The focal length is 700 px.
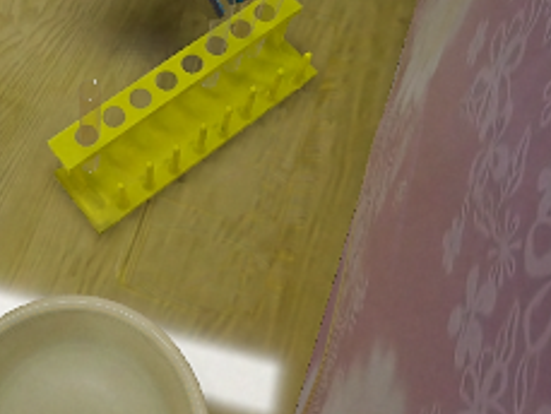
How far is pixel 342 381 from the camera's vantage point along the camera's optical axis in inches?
24.19

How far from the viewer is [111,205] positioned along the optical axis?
2.261 feet

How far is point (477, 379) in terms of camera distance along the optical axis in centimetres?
38.2

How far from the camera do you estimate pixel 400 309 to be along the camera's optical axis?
0.530 meters

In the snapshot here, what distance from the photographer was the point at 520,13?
0.448m

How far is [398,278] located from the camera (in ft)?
1.807

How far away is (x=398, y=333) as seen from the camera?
0.523 m

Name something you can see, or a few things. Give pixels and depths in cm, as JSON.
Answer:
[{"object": "yellow test tube rack", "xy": [143, 164], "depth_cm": 70.8}]

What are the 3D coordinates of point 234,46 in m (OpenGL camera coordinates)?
(-0.044, 0.158, -0.679)

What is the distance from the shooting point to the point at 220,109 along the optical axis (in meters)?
0.742
